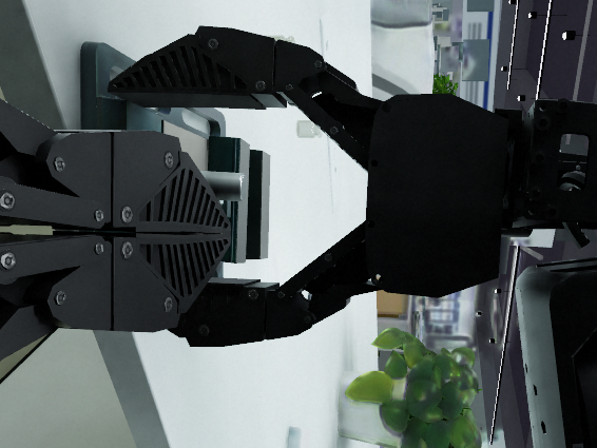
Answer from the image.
Seen from the camera, the green plant at column 426, row 415 lies further off than the spot at pixel column 543, row 384 by about 0.73 m.
Relative to the camera, the spot at pixel column 288, row 131 sits at a depth of 0.61 m.
Depth-wise, the spot at pixel column 478, row 141 exceeds the spot at pixel column 52, row 167 by 0.08 m.
From the lens, the spot at pixel column 451, row 439 is about 0.91 m away.
Of the two, the spot at pixel column 396, row 388 and the spot at pixel column 556, row 415, the one nearest the camera is the spot at pixel column 556, row 415.
The vector from the spot at pixel column 556, row 415 to the green plant at column 426, row 415 has a length of 0.80 m.
The segment joining the spot at pixel column 396, row 388 and the spot at pixel column 543, row 384 has a length of 0.84 m.
